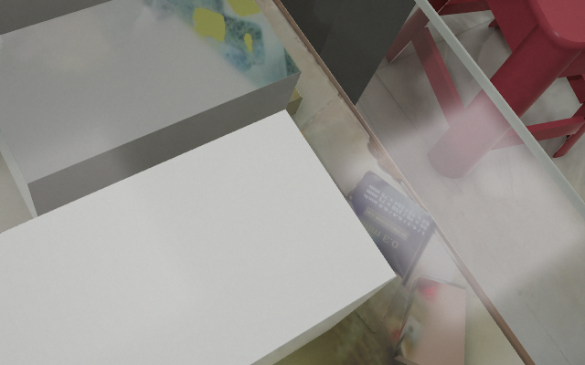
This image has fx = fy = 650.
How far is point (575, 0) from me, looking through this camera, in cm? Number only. 115.9
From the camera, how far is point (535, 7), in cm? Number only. 113.5
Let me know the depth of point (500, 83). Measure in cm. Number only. 124.0
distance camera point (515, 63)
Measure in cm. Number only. 119.7
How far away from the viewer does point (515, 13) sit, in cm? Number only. 118.0
